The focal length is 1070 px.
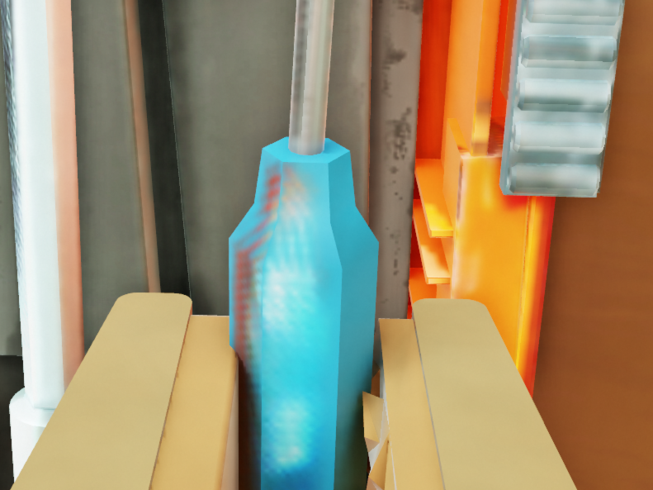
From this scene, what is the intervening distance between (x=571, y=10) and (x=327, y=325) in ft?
0.073

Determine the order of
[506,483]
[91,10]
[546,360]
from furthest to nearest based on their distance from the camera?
[546,360]
[91,10]
[506,483]

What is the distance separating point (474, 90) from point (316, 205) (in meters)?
0.027

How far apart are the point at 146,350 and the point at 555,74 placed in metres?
0.028

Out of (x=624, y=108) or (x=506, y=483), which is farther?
(x=624, y=108)

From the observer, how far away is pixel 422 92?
9.3 centimetres

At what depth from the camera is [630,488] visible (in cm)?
11.3

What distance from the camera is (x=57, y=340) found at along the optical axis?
7.8cm

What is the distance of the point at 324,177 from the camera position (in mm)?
52

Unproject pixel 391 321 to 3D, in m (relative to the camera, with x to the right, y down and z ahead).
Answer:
(0.004, 0.004, 0.061)

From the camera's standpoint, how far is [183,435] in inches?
1.99

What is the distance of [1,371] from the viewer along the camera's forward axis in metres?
0.101

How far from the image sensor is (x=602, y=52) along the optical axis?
0.196 feet

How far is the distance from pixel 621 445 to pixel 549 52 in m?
0.063

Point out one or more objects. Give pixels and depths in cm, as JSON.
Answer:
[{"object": "silver extension bar", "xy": [58, 302], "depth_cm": 7.6}, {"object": "small blue screwdriver", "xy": [317, 392], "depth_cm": 5.6}]

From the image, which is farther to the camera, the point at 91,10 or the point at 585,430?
the point at 585,430

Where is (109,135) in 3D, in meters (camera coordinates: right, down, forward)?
(-0.017, -0.009, 0.085)

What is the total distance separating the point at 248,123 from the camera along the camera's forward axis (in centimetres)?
8.9
